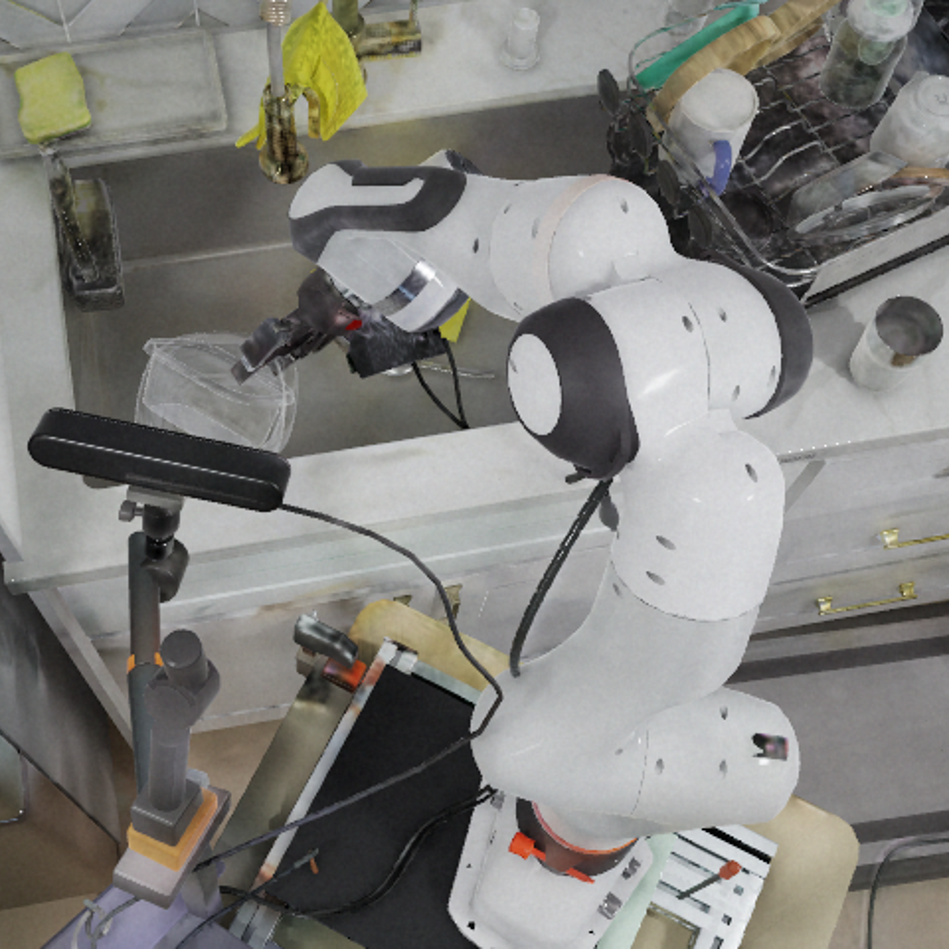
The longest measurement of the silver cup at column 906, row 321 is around 11 centimeters.
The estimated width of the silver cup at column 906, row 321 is 7 centimeters.
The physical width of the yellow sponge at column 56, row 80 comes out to 8 centimeters.
